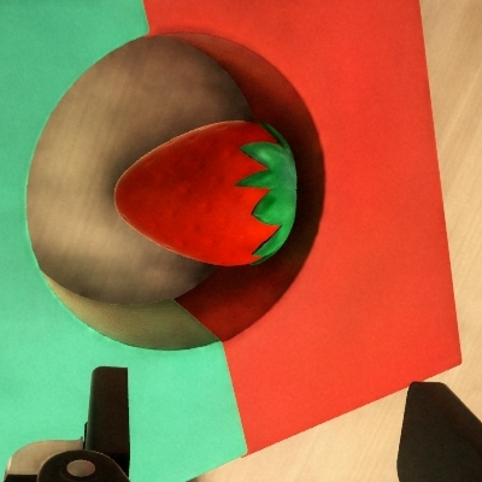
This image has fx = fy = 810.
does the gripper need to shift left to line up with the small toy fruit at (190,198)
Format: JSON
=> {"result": true}
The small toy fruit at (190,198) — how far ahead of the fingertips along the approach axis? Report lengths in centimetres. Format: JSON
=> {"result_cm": 4.7}
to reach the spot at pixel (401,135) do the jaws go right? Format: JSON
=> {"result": true}
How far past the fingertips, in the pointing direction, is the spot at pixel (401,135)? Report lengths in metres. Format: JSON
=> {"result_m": 0.061}
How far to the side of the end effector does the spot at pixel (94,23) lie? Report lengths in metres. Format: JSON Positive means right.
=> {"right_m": -0.034}
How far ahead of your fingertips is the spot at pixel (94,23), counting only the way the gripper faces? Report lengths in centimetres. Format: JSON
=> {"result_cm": 3.5}
